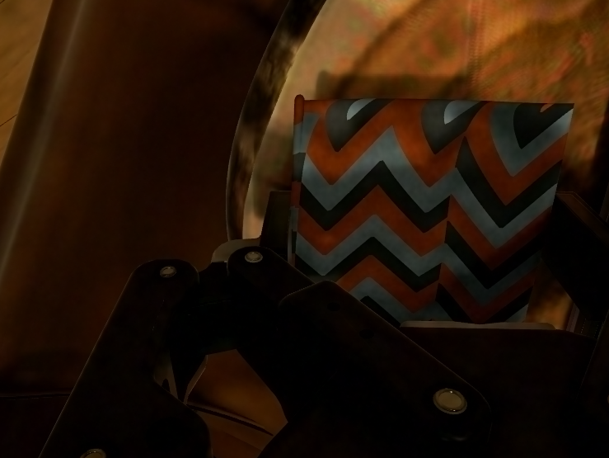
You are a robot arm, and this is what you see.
measured depth of point [73, 416]	7.6 cm
measured depth of point [175, 417]	7.6 cm
measured depth of point [587, 36]	15.2 cm
